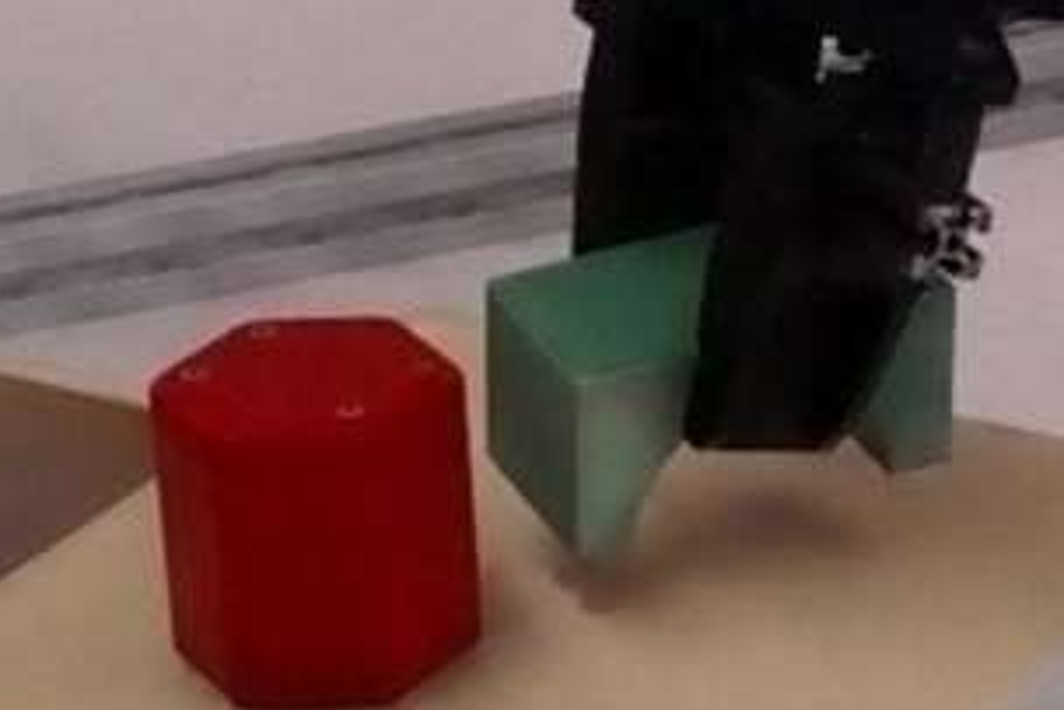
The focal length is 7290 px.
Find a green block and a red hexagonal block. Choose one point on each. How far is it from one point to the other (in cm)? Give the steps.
Green block: pixel (565, 372), depth ≈ 98.7 cm
Red hexagonal block: pixel (274, 470), depth ≈ 97.2 cm
Offset in the image plane ≈ 4.1 cm
Depth offset = 98.7 - 97.2 = 1.5 cm
Straight-line distance = sqrt(offset in the image plane^2 + depth offset^2) = sqrt(4.1^2 + 1.5^2) = 4.4 cm
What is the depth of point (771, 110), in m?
0.991
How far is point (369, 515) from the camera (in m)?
0.974
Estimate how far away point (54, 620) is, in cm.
102.0
